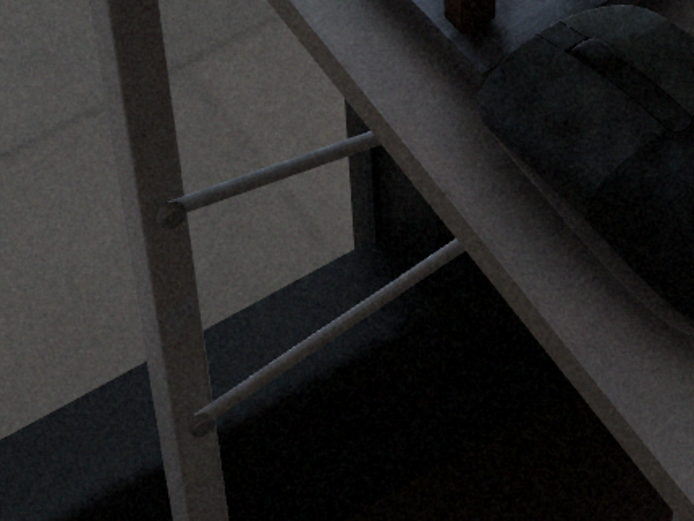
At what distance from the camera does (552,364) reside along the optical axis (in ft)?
5.50

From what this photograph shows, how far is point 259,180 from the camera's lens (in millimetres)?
1249

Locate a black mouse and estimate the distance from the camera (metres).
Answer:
(665,194), 0.822 metres

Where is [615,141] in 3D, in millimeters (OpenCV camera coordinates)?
(70, -31, 832)

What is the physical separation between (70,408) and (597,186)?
0.75 meters

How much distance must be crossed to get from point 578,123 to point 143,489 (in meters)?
0.73

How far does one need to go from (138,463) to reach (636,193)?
0.74m

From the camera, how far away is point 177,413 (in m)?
1.35

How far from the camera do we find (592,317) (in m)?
0.85

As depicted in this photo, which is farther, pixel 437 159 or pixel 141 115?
pixel 141 115

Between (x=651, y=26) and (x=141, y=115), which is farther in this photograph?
(x=141, y=115)

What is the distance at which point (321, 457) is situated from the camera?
63.31 inches

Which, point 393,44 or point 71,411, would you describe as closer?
point 393,44

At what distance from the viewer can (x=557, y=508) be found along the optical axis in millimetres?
1668

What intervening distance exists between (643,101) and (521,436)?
86.7cm

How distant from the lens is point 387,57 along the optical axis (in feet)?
2.95

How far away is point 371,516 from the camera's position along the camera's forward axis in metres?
1.67

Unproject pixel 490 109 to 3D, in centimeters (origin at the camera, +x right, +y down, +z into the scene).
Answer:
(3.9, -4.1, 86.2)
